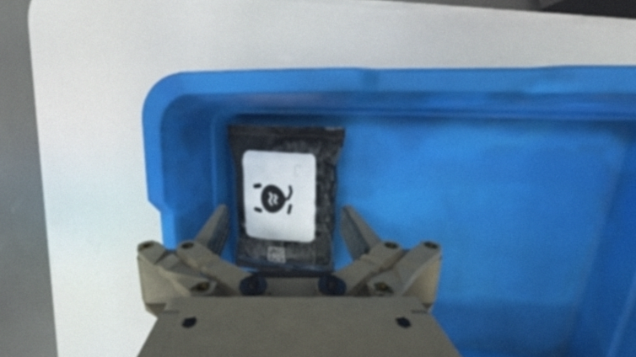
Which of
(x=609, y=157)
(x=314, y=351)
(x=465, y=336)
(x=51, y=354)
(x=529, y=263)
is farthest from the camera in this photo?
(x=51, y=354)

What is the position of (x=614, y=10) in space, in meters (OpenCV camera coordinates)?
(0.572, -0.336, 0.632)

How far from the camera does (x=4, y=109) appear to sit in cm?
96.8

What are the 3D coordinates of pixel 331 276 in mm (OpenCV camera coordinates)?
(3, 35, 106)

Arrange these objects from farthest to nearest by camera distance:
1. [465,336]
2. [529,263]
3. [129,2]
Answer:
1. [465,336]
2. [529,263]
3. [129,2]

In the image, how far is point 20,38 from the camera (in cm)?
88.7

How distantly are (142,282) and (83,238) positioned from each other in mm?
208

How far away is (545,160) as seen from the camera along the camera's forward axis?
0.220 metres

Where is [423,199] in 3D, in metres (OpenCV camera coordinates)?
(0.076, 0.015, 0.231)

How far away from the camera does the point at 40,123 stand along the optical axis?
0.224 metres

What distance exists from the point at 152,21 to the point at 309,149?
161mm

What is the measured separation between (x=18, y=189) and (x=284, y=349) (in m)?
1.649

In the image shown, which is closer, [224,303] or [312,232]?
[224,303]

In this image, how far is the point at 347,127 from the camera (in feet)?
0.711

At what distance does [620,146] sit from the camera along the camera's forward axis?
0.215 metres

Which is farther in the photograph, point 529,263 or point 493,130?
point 529,263

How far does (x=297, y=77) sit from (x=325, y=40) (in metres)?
0.085

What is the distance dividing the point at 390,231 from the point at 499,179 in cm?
8.5

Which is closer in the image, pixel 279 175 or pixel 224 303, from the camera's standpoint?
pixel 224 303

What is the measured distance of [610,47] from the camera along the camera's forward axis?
0.660ft

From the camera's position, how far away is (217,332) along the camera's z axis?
77 mm

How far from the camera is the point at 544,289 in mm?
249

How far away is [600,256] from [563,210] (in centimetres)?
3.9
